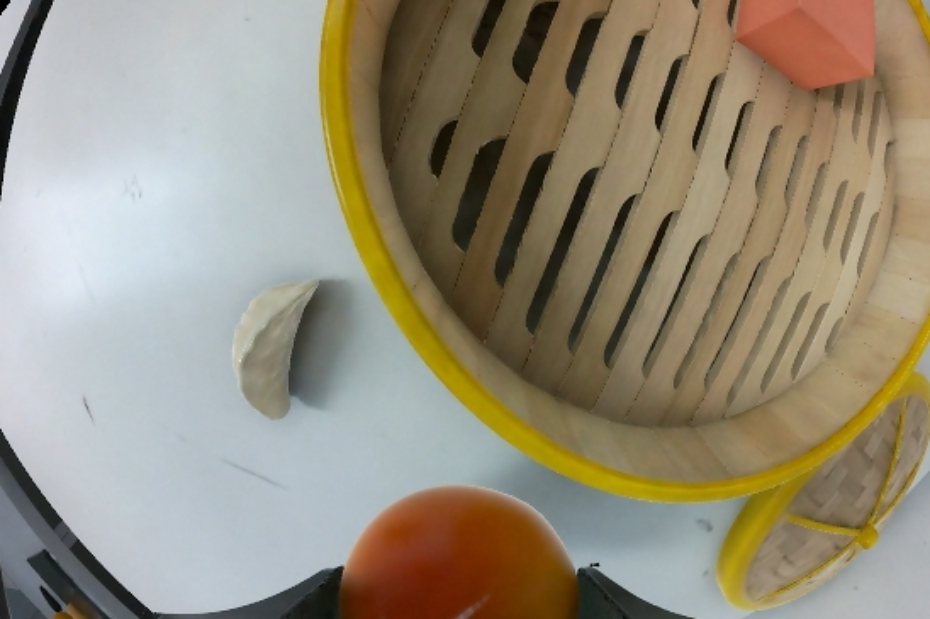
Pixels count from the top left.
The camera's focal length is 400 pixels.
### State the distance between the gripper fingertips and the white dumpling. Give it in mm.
around 107 mm

